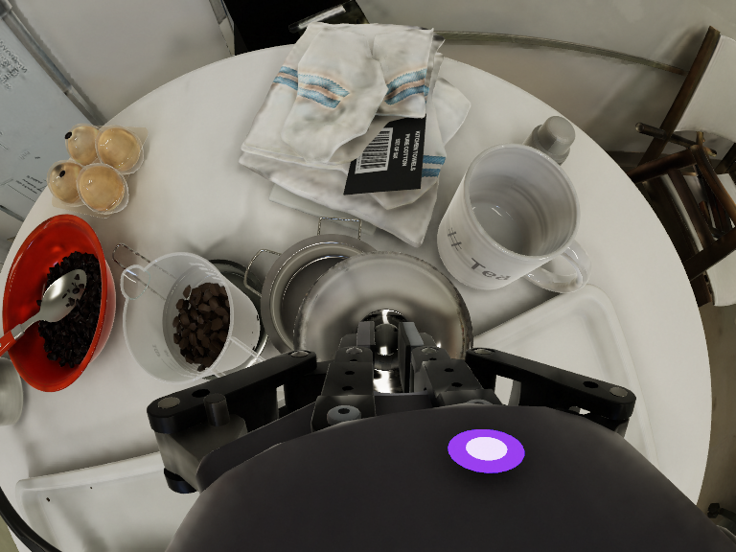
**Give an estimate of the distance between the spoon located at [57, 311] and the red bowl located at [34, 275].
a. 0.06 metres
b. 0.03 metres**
a.

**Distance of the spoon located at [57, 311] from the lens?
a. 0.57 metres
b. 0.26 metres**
b.

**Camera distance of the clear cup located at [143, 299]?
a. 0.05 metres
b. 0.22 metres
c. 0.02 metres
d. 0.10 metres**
b.

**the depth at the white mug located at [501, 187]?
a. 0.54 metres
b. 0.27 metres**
b.

